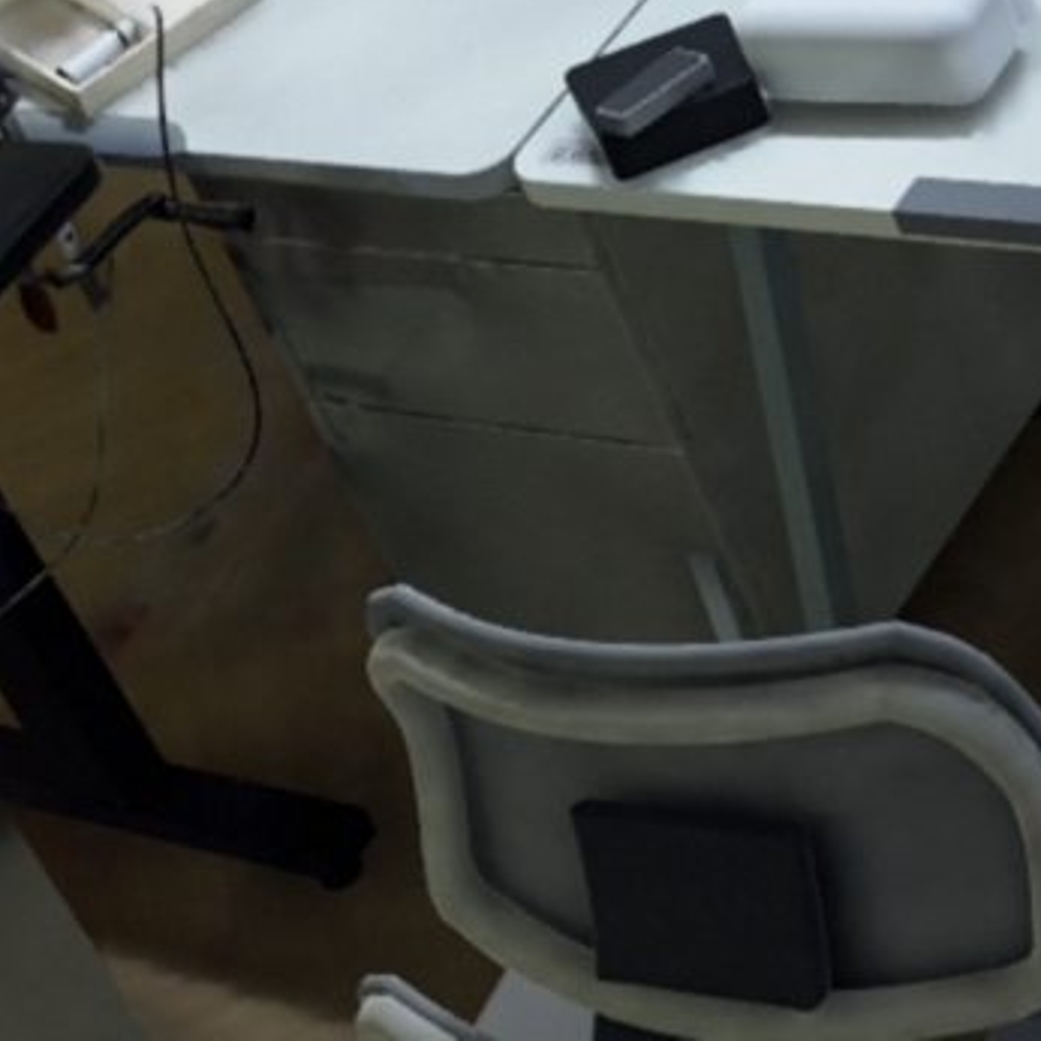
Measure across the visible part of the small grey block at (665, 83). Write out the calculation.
Actual size ≈ 8.6 cm
Edges: (605, 126), (706, 54)
Size in pixels = sqrt((706 - 605)^2 + (126 - 54)^2) = 124 px
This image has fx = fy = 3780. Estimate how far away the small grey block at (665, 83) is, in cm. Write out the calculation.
Distance = focal length * actual size / size in pixels = 3780 * 8.6 / 124 = 262.2 cm
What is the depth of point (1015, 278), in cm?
331.4
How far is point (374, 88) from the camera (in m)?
2.903
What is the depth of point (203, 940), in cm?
334.1
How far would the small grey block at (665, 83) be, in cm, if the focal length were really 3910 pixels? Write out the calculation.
Distance = focal length * actual size / size in pixels = 3910 * 8.6 / 124 = 271.2 cm
